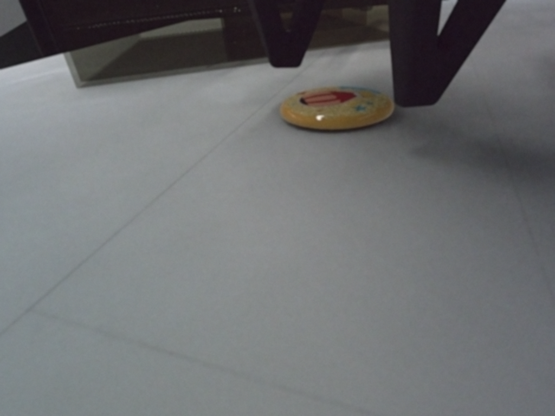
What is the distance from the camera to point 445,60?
9.5cm

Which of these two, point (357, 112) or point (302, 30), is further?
point (302, 30)

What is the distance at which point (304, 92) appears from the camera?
0.151m

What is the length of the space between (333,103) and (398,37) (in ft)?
0.155

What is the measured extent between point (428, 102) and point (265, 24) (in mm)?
80

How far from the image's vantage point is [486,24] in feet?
0.310

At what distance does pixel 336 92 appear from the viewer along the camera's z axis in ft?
0.475

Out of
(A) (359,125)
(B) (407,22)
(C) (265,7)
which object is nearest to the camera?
(B) (407,22)

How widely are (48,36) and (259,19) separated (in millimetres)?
1923

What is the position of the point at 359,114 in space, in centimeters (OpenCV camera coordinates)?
(2.9, -3.3, 12.5)

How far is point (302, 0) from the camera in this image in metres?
0.154

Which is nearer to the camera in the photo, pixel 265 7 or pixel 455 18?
pixel 455 18

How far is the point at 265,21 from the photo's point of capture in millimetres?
148

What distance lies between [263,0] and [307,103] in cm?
4.7

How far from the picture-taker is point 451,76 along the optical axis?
100mm

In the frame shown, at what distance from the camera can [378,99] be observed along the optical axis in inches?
5.32

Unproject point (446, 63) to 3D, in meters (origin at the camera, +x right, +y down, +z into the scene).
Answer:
(0.045, -0.039, 0.096)
